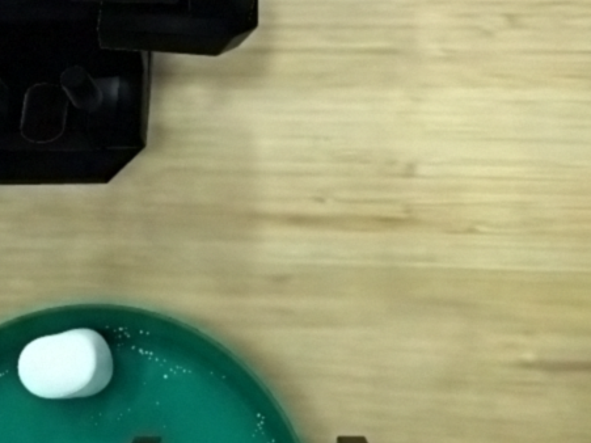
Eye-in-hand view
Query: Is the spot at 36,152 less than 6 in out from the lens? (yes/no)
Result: No
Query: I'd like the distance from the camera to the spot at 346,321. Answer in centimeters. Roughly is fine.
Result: Its depth is about 30 cm.
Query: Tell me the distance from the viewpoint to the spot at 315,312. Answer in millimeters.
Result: It's roughly 300 mm from the lens.
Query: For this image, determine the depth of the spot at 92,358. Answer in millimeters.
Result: About 261 mm.
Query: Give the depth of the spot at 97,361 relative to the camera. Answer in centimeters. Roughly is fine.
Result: Looks like 26 cm.
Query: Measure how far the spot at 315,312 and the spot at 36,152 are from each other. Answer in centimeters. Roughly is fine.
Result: Approximately 15 cm.
